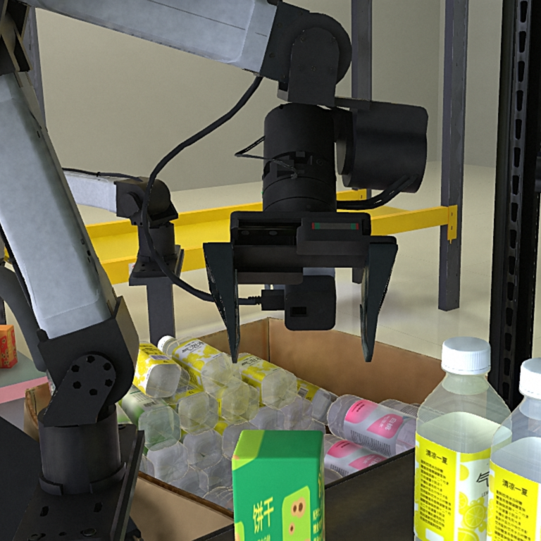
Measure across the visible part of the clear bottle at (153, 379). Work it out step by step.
Actual size ≈ 6.4 cm
Edge pixels: (143, 393), (170, 358)
Apparent size = √((170 - 143)² + (393 - 358)²) = 44 px
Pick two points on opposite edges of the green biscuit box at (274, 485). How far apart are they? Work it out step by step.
Actual size ≈ 5.8 cm
Edge pixels: (232, 486), (324, 484)
Apparent size = √((324 - 232)² + (486 - 484)²) = 92 px
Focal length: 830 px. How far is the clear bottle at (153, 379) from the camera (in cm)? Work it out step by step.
Distance from the camera = focal length × actual size / apparent size = 830 × 6.4 / 44 = 120.7 cm
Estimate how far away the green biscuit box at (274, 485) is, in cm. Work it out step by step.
Distance from the camera = focal length × actual size / apparent size = 830 × 5.8 / 92 = 52.3 cm
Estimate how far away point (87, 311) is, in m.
0.634
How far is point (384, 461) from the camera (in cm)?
74.0
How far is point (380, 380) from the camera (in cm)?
136.1
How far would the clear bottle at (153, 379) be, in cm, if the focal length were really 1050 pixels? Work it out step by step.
Distance from the camera = focal length × actual size / apparent size = 1050 × 6.4 / 44 = 152.7 cm
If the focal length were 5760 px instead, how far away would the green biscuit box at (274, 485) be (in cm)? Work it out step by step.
Distance from the camera = focal length × actual size / apparent size = 5760 × 5.8 / 92 = 363.1 cm
